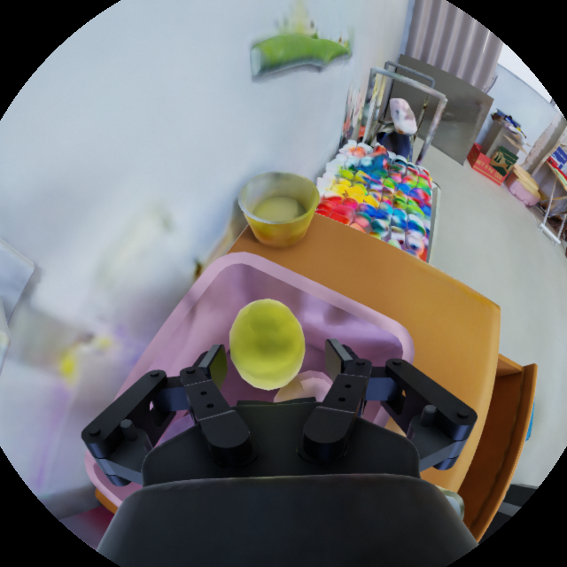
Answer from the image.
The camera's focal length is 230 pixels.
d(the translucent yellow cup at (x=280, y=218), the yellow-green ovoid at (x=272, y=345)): 201 mm
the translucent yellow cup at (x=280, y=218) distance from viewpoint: 272 mm
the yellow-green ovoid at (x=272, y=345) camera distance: 105 mm
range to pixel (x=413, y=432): 58 mm
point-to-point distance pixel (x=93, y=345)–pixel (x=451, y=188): 1706 mm
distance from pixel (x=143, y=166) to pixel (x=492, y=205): 1915 mm
